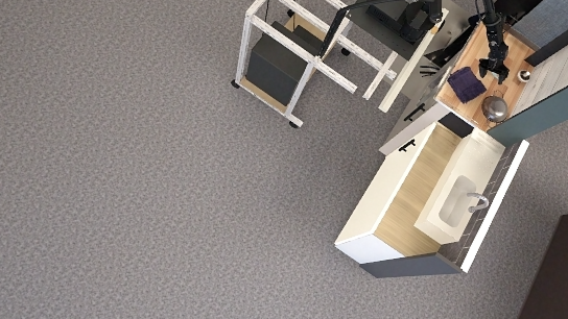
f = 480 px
> Checking: how far is the silver metal wok near (493, 107) from my camera right now? Answer in cm. Round it. Spell it out.
one hundred fifty-four centimetres
> Which sits in front relative to the camera, the spot at (280, 139) or the purple rag near (466, 88)?
the purple rag near (466, 88)
> What's the camera depth reading for the spot at (108, 145)? Answer in cm. Round it. Spell it out.
one hundred ninety-five centimetres
> depth from camera for the spot at (198, 290)
Answer in cm. Round it. Spell it out.
one hundred eighty-six centimetres
> How far apart, point to point, are the purple rag near (466, 88) and the silver metal wok near (493, 107)? Answer in cm. Round it. Spell it out.
eleven centimetres
> What depth would a depth sensor at the camera report for the spot at (296, 288)? Answer in cm. Round it. Spell it out.
one hundred ninety-two centimetres
> Am I right that the spot at (31, 280) is closer to the camera than the spot at (491, 250), or not? Reply YES or NO.
YES
> From the viewpoint of this shot, is the spot at (52, 78) under 90 centimetres away? Reply YES or NO.
NO
